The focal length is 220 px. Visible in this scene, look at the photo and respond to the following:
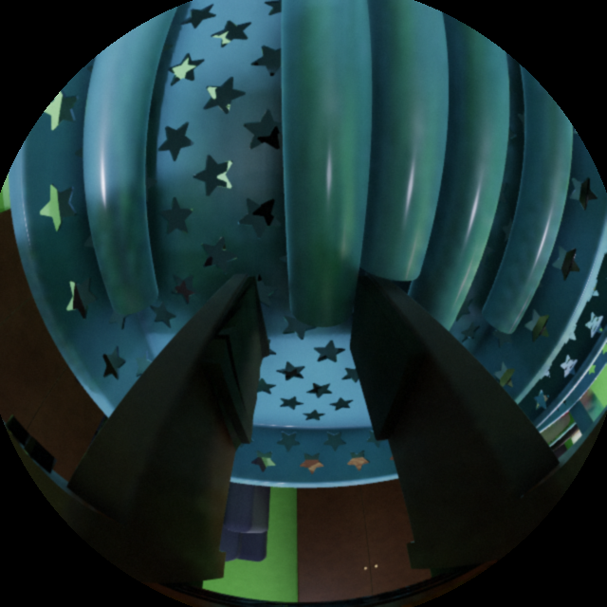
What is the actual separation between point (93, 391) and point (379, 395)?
0.090 meters

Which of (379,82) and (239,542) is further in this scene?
(239,542)

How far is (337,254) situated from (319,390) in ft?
0.330

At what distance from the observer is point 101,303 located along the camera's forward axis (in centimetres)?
5.1

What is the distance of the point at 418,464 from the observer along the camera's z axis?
2.6 cm

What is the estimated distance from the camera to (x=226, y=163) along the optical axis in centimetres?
6.3

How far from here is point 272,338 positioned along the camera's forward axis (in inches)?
3.11

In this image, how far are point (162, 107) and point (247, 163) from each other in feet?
0.113

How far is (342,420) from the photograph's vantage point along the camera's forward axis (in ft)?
0.368

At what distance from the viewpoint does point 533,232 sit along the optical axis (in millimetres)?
42

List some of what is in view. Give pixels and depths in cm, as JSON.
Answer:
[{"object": "long blue rod", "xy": [314, 101], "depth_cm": 2.8}]

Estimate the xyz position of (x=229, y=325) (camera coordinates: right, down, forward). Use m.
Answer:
(-0.013, 0.004, 0.038)

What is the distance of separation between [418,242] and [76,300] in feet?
1.348

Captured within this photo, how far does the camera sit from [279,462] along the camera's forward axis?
3.79 inches

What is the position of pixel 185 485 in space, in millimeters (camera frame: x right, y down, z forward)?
(-15, 22, 18)

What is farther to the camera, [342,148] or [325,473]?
[325,473]

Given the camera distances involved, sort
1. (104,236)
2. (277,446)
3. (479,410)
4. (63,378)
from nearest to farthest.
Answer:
(479,410)
(104,236)
(277,446)
(63,378)

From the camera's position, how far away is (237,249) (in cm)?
6.2
